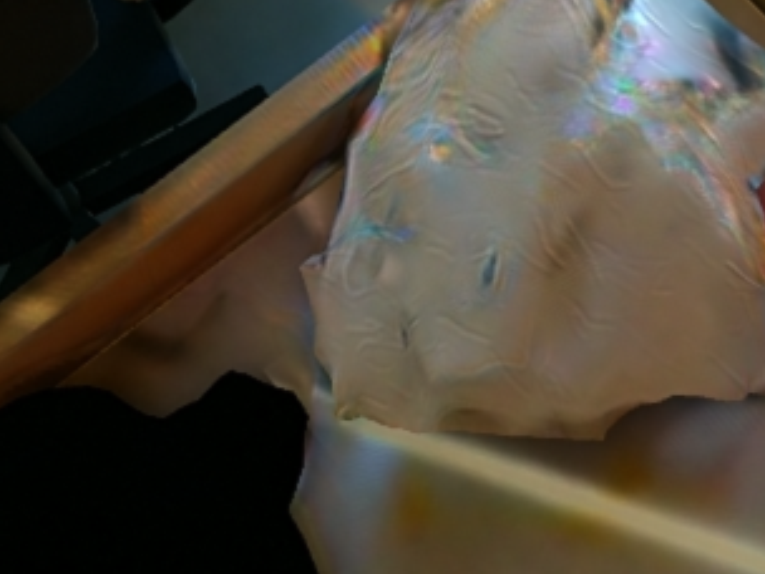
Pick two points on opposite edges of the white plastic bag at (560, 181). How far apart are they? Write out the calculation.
Physical span ≈ 25.9 cm
Edge pixels: (345, 159), (759, 202)
Span in the image = √((759 − 345)² + (202 − 159)²) = 416 px
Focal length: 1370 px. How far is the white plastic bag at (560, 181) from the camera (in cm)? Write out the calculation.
Depth = focal length × physical span ÷ span in the image = 1370 × 25.9 ÷ 416 = 85.3 cm
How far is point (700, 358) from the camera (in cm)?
84.6
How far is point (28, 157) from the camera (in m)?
1.242
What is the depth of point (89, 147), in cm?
128.2
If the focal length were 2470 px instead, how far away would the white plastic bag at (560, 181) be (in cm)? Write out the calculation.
Depth = focal length × physical span ÷ span in the image = 2470 × 25.9 ÷ 416 = 153.8 cm
